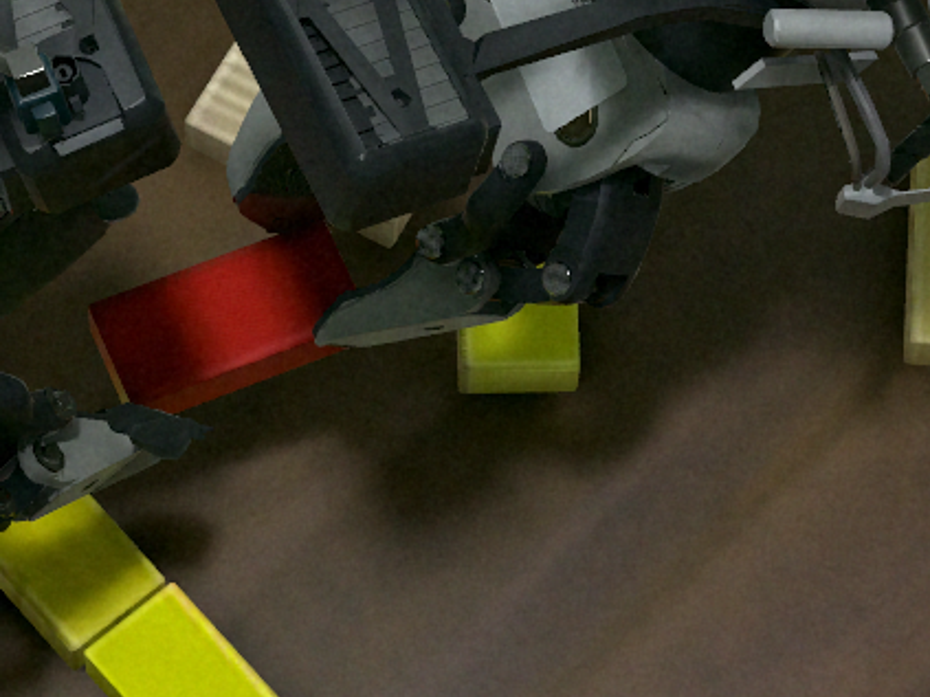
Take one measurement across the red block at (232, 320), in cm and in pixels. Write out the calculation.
True size ≈ 6.2 cm
Edges: (108, 367), (351, 277)
Size in pixels = √((351 - 108)² + (367 - 277)²) = 259 px
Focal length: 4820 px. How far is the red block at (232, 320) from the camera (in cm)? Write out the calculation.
Distance from the camera = focal length · true size / size in pixels = 4820 · 6.2 / 259 = 115.4 cm
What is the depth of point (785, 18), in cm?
103.5
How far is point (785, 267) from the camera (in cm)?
122.3
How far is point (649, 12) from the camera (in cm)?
101.9
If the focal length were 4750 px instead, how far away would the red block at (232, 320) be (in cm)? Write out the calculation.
Distance from the camera = focal length · true size / size in pixels = 4750 · 6.2 / 259 = 113.7 cm
